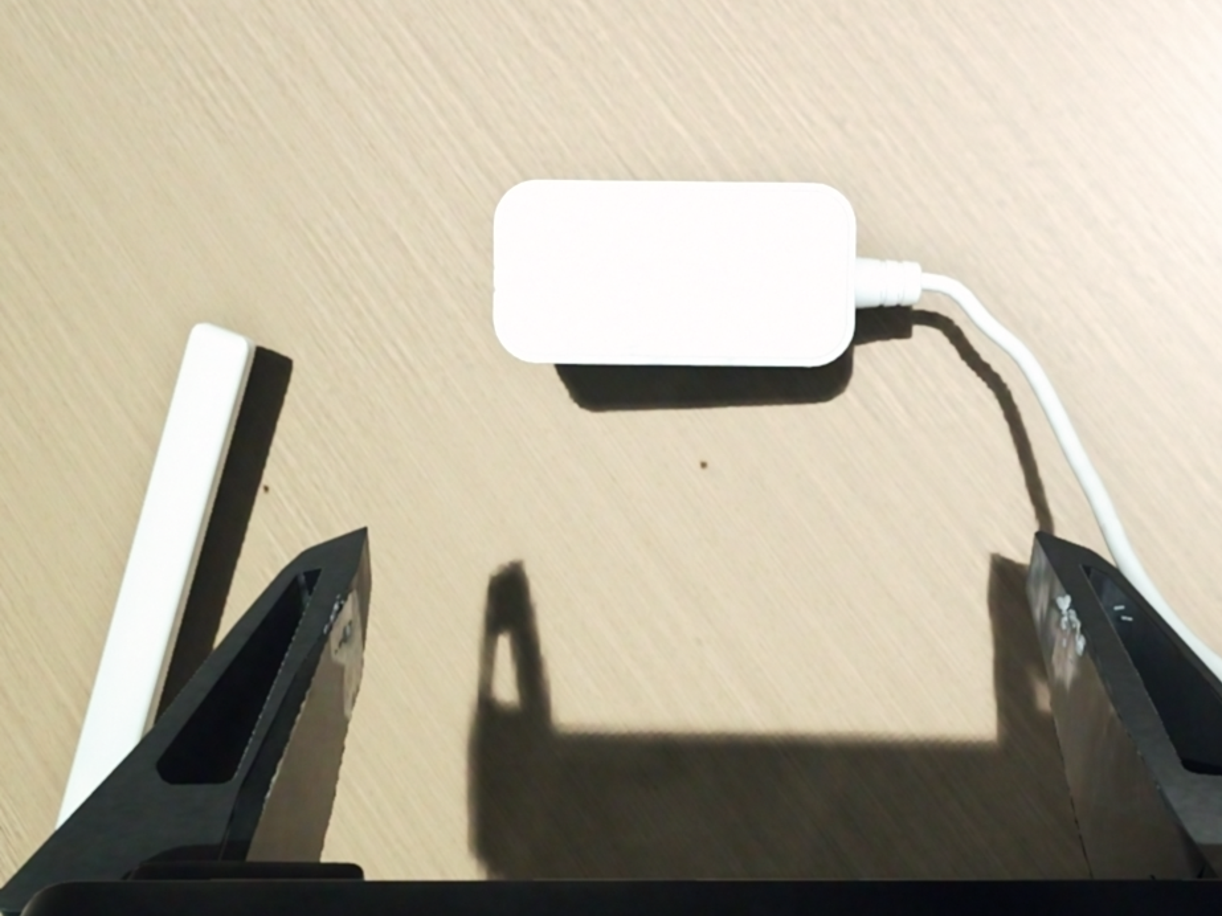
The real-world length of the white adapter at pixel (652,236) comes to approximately sixty-six millimetres.
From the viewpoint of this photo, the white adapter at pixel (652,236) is two hundred nine millimetres away.
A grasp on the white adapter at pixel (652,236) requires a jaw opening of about twenty-eight millimetres.
